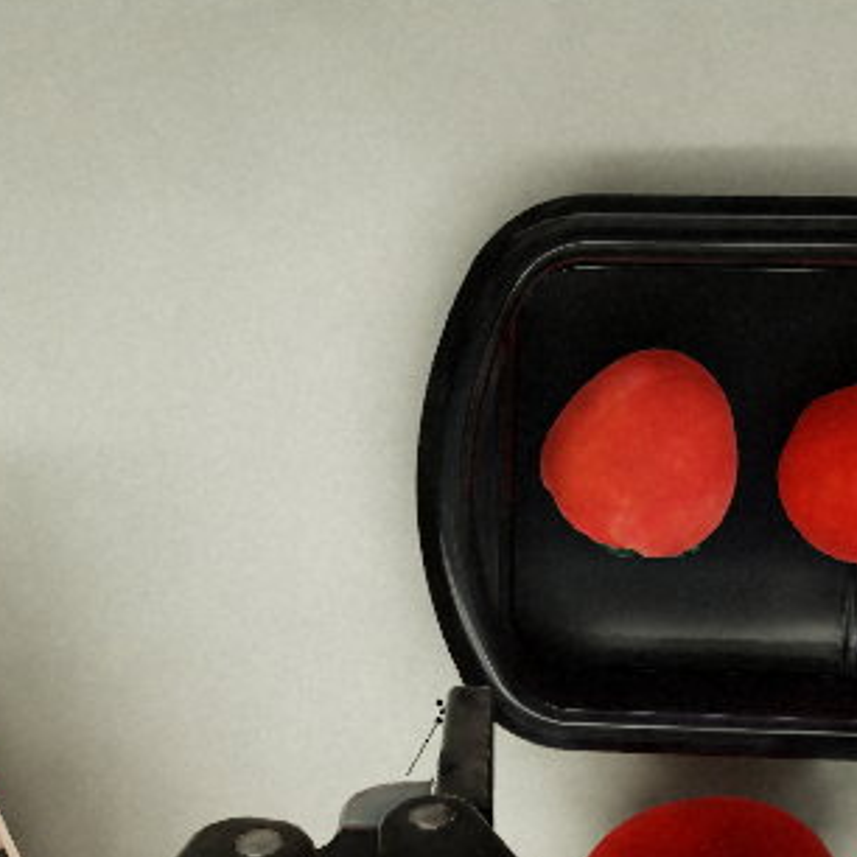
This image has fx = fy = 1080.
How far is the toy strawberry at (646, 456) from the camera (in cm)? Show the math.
Physical size ≈ 5.2 cm
Opposite edges: (591, 540), (705, 369)
Size in the image = √((705 - 591)² + (540 - 369)²) = 206 px
Depth = focal length · physical size / size in the image = 1080 · 5.2 / 206 = 27.3 cm
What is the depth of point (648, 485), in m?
0.267
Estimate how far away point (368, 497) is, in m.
0.327
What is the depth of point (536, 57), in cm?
30.0
